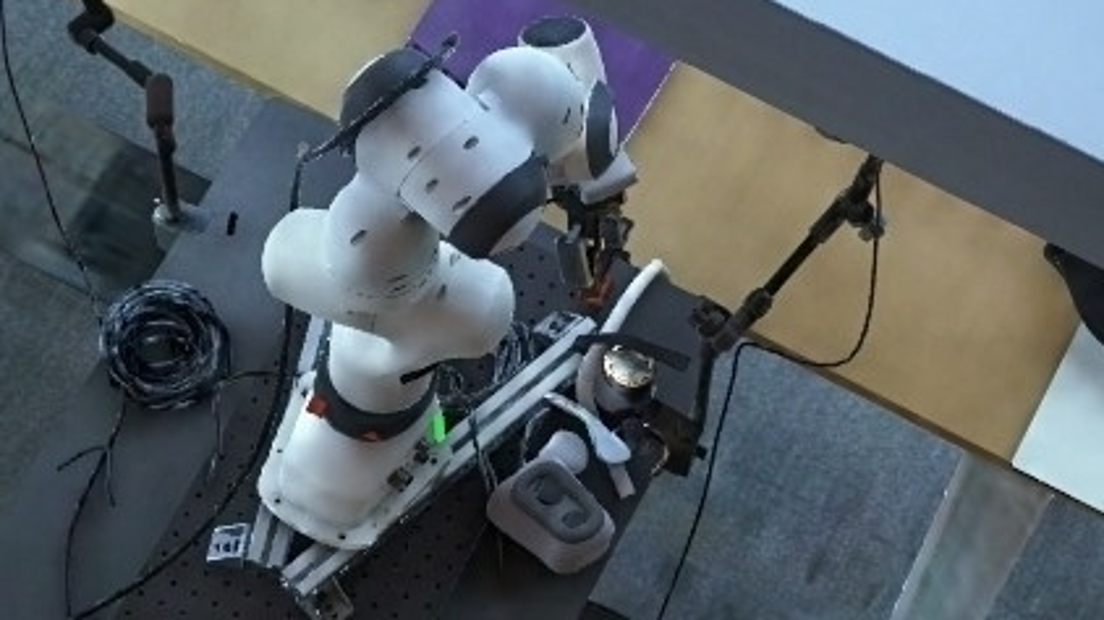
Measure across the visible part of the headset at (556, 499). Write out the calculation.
True size ~ 12.0 cm
Edges: (523, 543), (588, 459)
Size in pixels = sqrt((588 - 523)**2 + (543 - 459)**2) = 106 px
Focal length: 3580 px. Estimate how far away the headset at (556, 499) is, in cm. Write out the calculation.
Depth = focal length * true size / size in pixels = 3580 * 12.0 / 106 = 405.3 cm
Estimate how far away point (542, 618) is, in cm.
387.7
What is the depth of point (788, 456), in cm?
491.4
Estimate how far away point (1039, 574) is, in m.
4.871
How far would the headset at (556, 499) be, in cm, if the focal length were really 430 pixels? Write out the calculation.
Depth = focal length * true size / size in pixels = 430 * 12.0 / 106 = 48.7 cm
